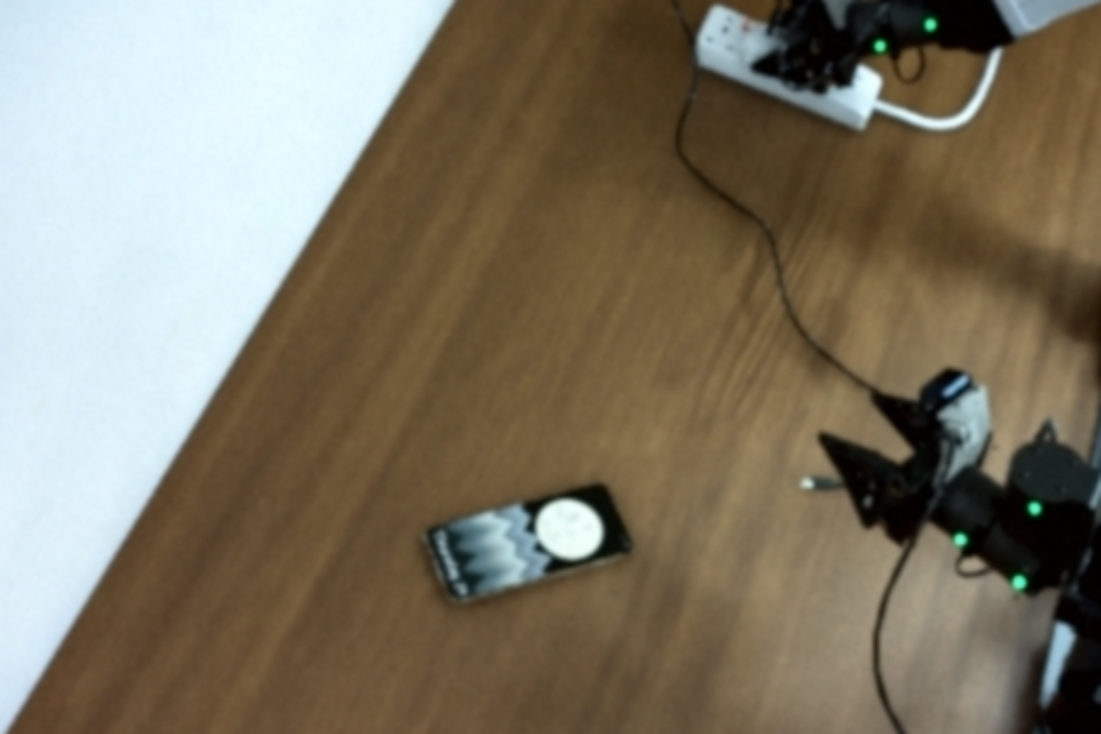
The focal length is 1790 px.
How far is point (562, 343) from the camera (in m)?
1.613
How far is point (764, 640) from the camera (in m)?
1.508
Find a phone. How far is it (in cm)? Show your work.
Position in the image: (494, 540)
Opposite edges: (435, 568), (621, 515)
Span in pixels = sqrt((621 - 435)^2 + (568 - 515)^2) = 193 px
Actual span ≈ 16.6 cm
Depth = focal length * actual span / span in pixels = 1790 * 16.6 / 193 = 154.0 cm
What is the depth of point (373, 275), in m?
1.597
